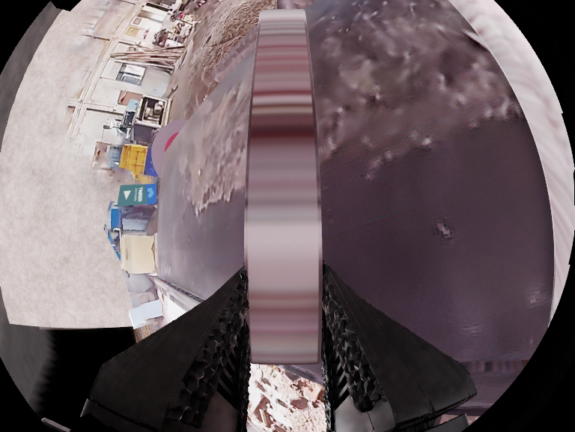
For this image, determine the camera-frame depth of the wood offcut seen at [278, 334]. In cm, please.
8cm.
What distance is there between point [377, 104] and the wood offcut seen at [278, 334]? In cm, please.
12cm.
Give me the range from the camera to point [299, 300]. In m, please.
0.08m.
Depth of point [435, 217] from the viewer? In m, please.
0.08m.
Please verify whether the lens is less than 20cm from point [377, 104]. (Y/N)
Y.
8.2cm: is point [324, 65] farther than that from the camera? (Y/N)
Y.
